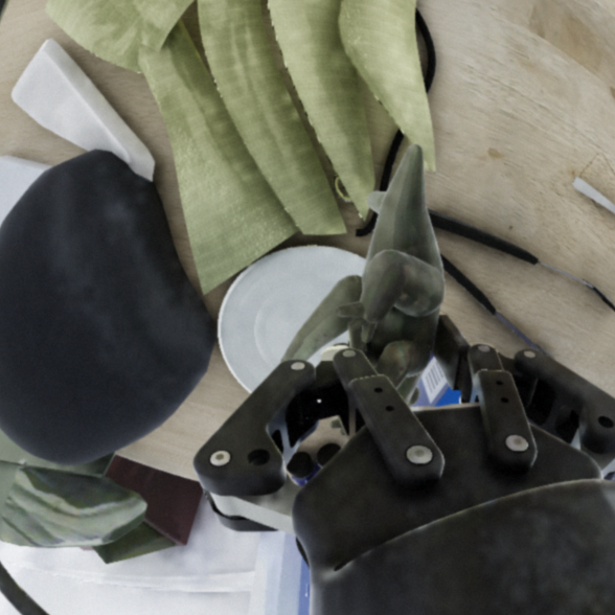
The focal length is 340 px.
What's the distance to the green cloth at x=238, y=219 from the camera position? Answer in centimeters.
Looks like 22.2cm.
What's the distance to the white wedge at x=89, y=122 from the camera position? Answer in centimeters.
Looks like 20.3cm.
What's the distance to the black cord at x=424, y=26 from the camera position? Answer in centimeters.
Looks like 18.0cm.
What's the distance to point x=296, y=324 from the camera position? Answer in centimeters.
Looks like 29.5cm.
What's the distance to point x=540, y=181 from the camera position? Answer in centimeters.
Looks like 22.4cm.
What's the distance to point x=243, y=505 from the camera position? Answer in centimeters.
Looks like 7.5cm.
